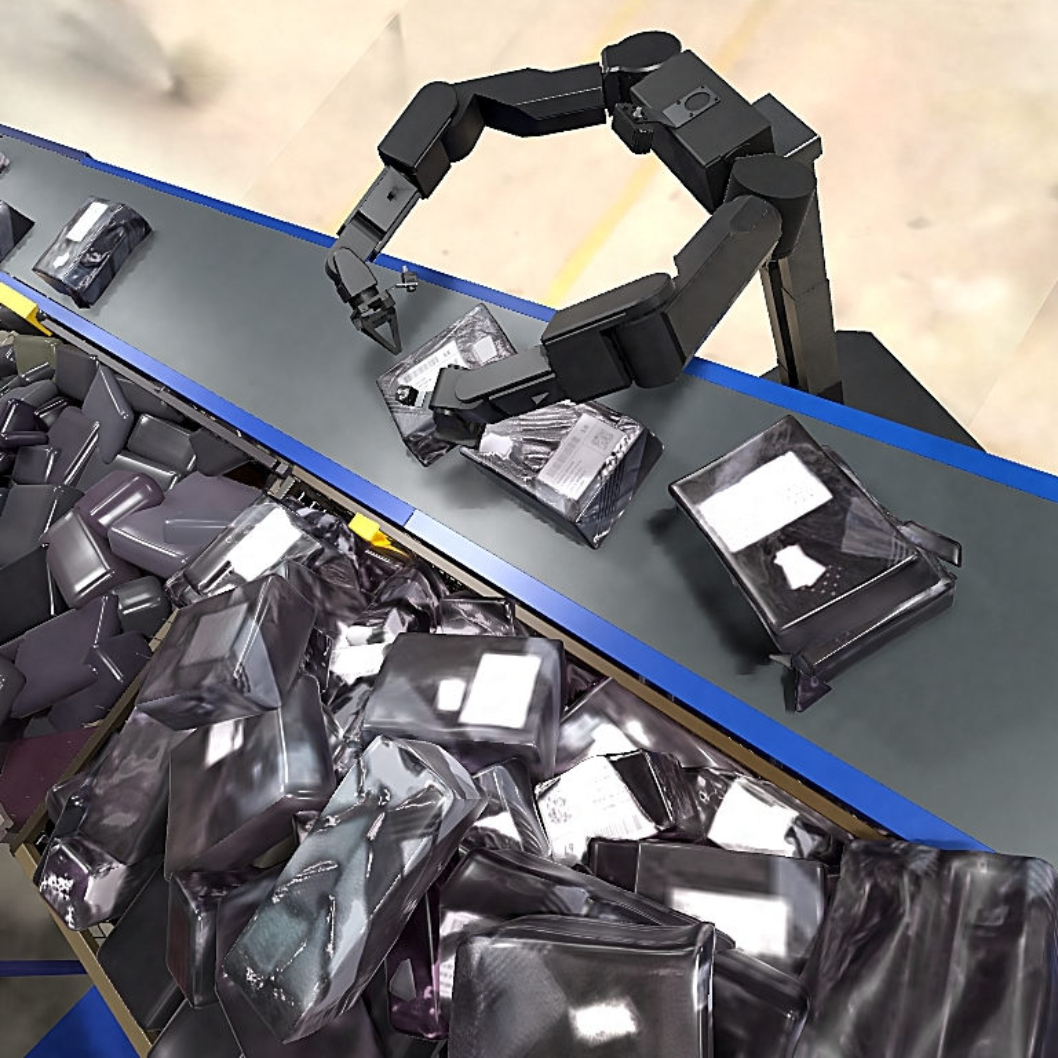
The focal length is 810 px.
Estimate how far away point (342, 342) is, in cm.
203.8
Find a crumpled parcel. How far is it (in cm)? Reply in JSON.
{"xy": [400, 835], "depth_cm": 90.2}
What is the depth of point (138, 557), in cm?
206.3
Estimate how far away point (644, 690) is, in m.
1.371
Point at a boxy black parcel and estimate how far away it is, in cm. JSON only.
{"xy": [88, 258], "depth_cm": 254.3}
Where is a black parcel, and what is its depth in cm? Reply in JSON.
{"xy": [814, 513], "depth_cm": 111.4}
